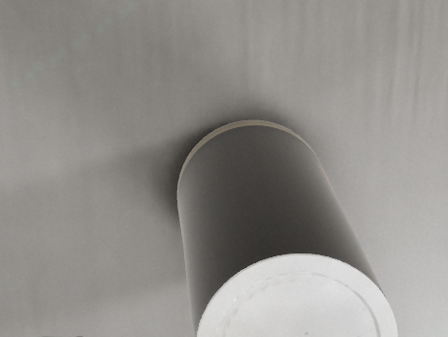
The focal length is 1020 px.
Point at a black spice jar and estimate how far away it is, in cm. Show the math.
Pixel: (239, 183)
Edges: (183, 245), (337, 199)
Size in the image = √((337 - 183)² + (245 - 199)²) = 161 px
Real size ≈ 3.7 cm
Distance from the camera = focal length · real size / size in the image = 1020 · 3.7 / 161 = 23.4 cm
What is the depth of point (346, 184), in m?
0.282
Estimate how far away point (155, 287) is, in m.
0.295
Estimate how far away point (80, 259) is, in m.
0.291
